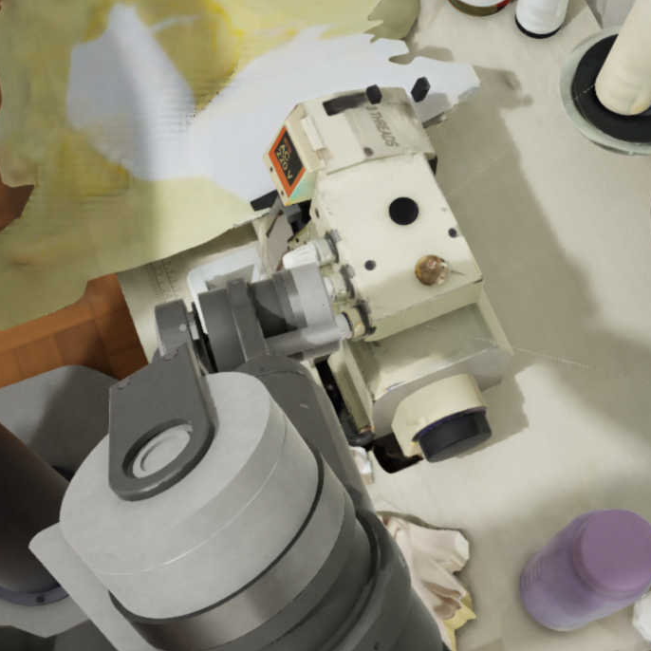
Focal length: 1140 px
Which is more close to camera, pixel x=214, y=49 or the cream overlock sewing machine at pixel x=380, y=134? Answer: The cream overlock sewing machine at pixel x=380, y=134.
Estimate depth: the cream thread cone at pixel x=634, y=98. Answer: 959 millimetres.
Which object has the greater depth, pixel x=372, y=473 or pixel x=61, y=550? Answer: Pixel x=372, y=473.
For the log: distance between pixel x=372, y=473 and the cream thread cone at pixel x=634, y=98? Answer: 394 millimetres.
I want to know how far pixel x=498, y=148 is from the camera. Answer: 1122 millimetres.
Q: distance between the cream overlock sewing machine at pixel x=380, y=134 and pixel x=498, y=148? Answer: 247 millimetres.
How far is pixel x=19, y=552 from me, looking through this camera? Answer: 1451 millimetres.
